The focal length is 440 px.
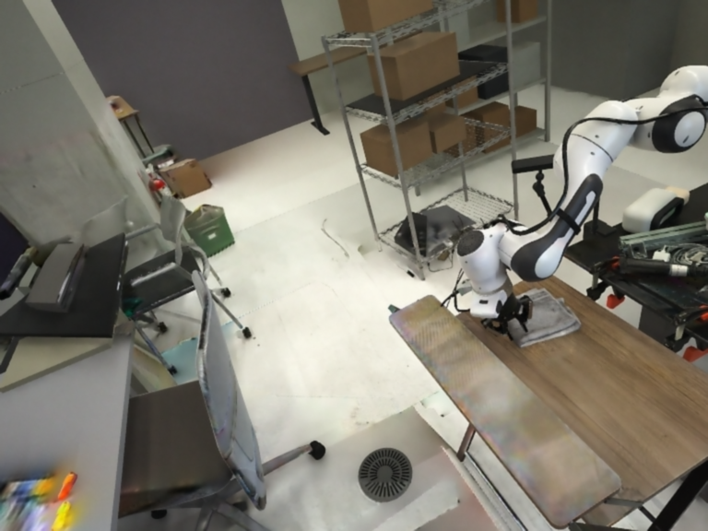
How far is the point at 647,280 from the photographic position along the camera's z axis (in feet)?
4.023

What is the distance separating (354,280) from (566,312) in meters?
1.667

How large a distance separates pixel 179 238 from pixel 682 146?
2044 mm

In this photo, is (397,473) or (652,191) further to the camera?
(397,473)

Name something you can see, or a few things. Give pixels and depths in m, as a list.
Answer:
- office chair [194, 444]: 1.444 m
- white rounded block [654, 213]: 1.347 m

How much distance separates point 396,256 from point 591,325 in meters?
1.735

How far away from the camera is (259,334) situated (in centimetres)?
258.5

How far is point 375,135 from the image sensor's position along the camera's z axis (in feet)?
7.760

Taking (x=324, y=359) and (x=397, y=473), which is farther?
(x=324, y=359)

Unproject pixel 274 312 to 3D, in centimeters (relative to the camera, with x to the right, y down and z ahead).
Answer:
(-49.2, 29.3, 270.9)

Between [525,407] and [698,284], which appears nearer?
[525,407]

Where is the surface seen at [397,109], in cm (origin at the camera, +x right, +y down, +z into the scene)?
(21.2, -75.7, 212.6)

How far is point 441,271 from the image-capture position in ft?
8.619

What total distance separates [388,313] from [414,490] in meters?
0.987

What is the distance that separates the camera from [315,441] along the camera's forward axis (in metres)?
1.863

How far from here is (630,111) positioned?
91.2 cm

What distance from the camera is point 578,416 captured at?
988mm

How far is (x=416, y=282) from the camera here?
2.603 m
